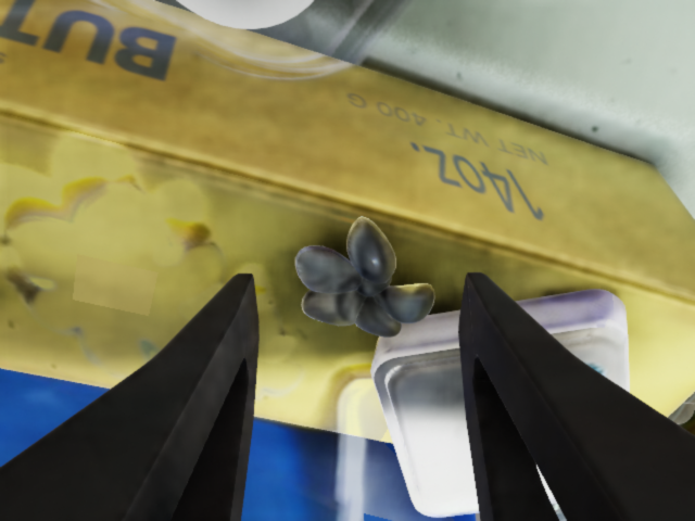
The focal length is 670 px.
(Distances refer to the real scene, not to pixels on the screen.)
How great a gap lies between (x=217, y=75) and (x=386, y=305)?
0.057m

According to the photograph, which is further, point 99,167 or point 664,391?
point 664,391

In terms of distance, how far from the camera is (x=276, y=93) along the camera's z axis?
13.6 centimetres

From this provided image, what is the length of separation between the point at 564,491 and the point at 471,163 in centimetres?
8.5

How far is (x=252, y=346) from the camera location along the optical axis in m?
0.113

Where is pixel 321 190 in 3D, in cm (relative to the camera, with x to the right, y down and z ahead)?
(-0.4, -1.2, 11.5)

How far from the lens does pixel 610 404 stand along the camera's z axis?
72mm

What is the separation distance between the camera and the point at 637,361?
0.461ft

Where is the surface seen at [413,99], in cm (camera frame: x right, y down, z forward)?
(1.5, -3.8, 15.7)

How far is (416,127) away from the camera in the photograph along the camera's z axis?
145mm

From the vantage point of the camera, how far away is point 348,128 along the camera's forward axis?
0.135 meters

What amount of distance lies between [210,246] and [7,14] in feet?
0.192

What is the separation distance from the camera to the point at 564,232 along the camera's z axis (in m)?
0.132

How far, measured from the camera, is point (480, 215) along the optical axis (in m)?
0.126

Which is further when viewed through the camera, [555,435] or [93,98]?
[93,98]

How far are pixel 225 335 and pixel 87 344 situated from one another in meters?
0.059

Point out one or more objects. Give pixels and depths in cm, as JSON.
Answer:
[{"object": "grey flower", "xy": [339, 281], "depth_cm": 11.7}]

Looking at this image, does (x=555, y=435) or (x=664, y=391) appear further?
(x=664, y=391)
